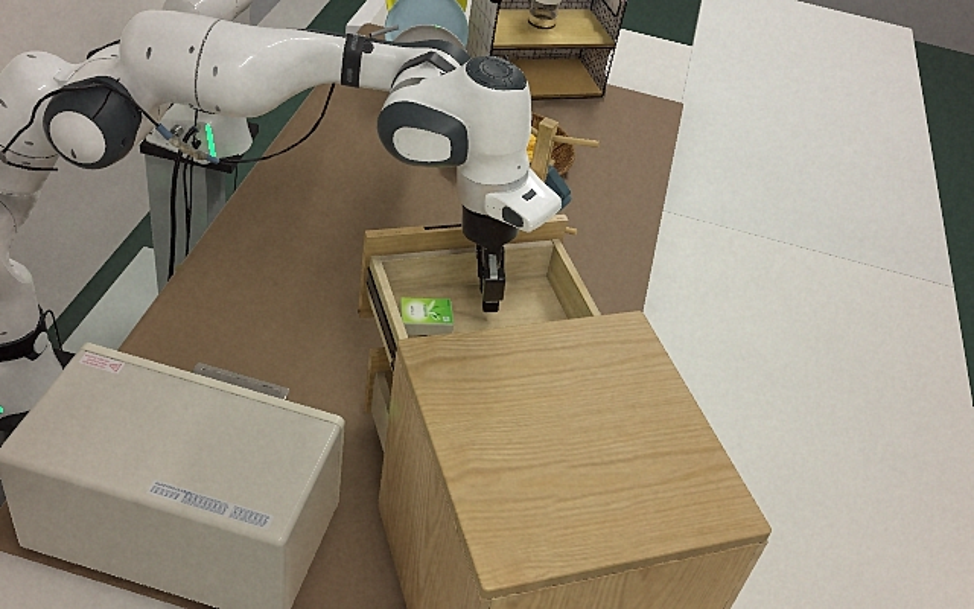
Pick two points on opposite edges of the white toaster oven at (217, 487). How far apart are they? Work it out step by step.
True size ≈ 39.4 cm
Endpoints: (18, 425), (329, 522)
Size in pixels = √((329 − 18)² + (522 − 425)²) = 326 px
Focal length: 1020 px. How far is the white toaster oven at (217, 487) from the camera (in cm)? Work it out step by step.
Depth = focal length × true size ÷ size in pixels = 1020 × 39.4 ÷ 326 = 123.3 cm
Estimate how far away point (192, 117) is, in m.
2.132
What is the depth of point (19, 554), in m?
1.308
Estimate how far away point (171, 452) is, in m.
1.213
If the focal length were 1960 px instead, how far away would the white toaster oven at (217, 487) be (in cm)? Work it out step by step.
Depth = focal length × true size ÷ size in pixels = 1960 × 39.4 ÷ 326 = 236.9 cm
